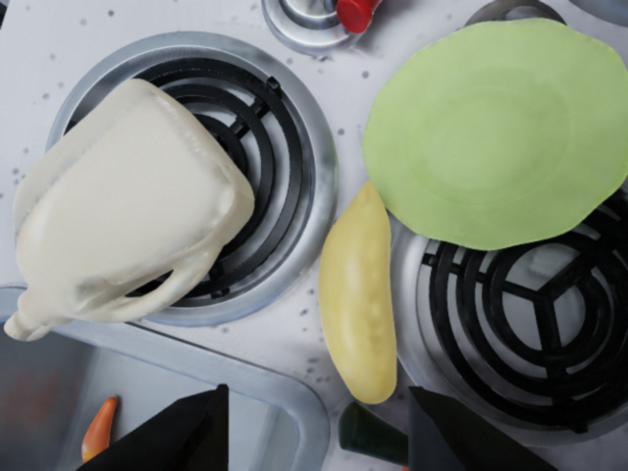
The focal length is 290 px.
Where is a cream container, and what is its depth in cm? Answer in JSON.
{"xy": [119, 198], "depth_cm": 9.1}
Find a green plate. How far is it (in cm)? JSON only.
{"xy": [529, 93], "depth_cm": 12.1}
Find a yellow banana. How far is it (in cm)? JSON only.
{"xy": [346, 297], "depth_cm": 10.9}
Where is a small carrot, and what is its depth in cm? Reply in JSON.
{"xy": [93, 437], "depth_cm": 19.5}
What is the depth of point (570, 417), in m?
0.123
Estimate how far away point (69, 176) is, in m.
0.091
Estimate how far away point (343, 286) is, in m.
0.110
